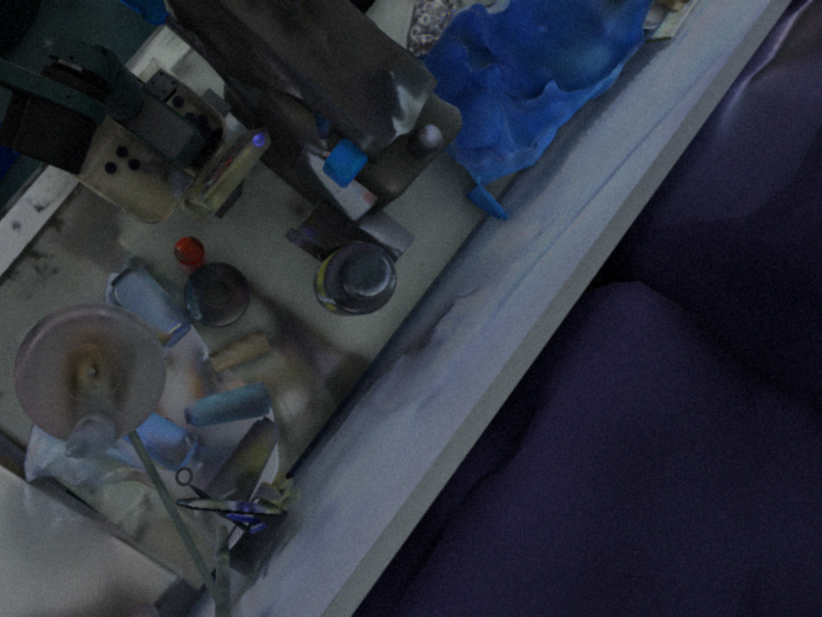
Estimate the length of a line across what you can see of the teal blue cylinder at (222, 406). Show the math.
Actual span ≈ 11.7 cm
Opposite edges: (185, 415), (270, 396)
Span in pixels = √((270 − 185)² + (415 − 396)²) = 87 px
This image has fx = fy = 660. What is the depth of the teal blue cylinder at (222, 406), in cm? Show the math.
Depth = focal length × actual span / span in pixels = 660 × 11.7 / 87 = 88.8 cm
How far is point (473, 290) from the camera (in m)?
0.847
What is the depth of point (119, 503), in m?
0.892
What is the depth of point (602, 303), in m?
0.648
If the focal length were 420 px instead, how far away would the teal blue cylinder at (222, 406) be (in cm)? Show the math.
Depth = focal length × actual span / span in pixels = 420 × 11.7 / 87 = 56.5 cm
